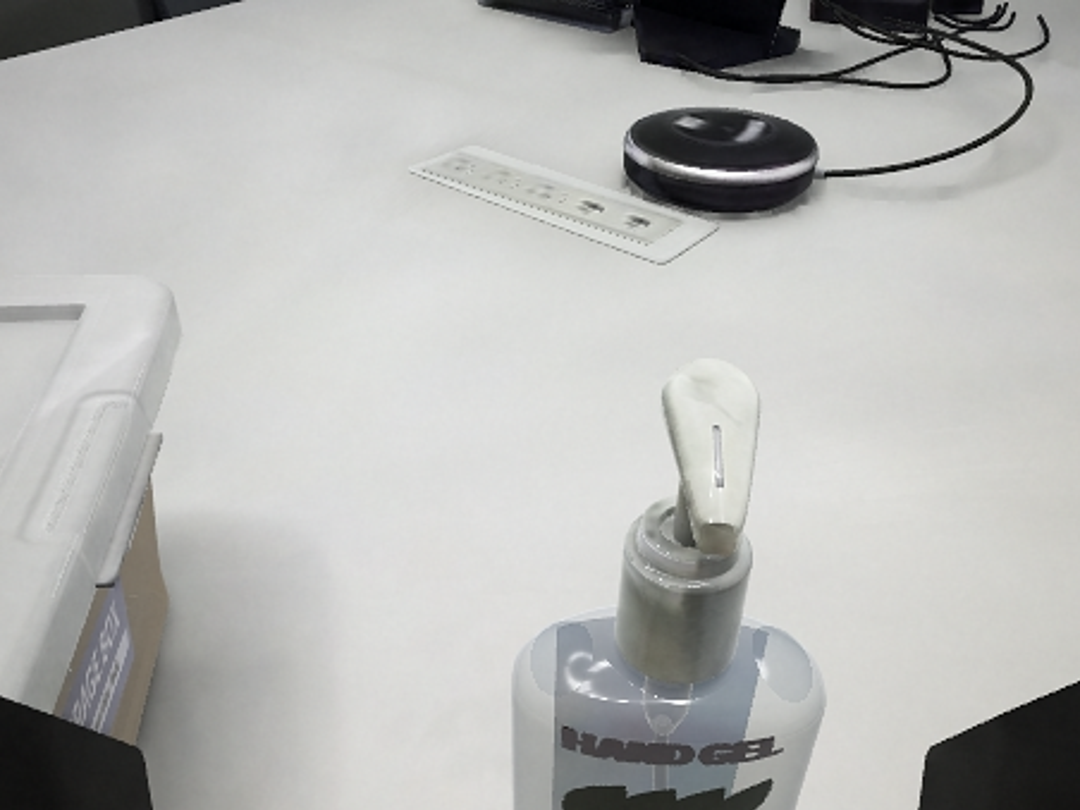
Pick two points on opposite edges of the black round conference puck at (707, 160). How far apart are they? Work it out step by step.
True size ≈ 13.3 cm
Endpoints: (624, 160), (819, 160)
Apparent size = 819 - 624 = 195 px
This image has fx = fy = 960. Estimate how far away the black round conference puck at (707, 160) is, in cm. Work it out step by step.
Distance = focal length * true size / apparent size = 960 * 13.3 / 195 = 65.5 cm
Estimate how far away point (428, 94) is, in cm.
82.5
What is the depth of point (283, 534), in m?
0.40
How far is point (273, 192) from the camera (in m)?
0.66
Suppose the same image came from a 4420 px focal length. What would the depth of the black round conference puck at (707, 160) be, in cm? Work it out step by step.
Distance = focal length * true size / apparent size = 4420 * 13.3 / 195 = 301.5 cm
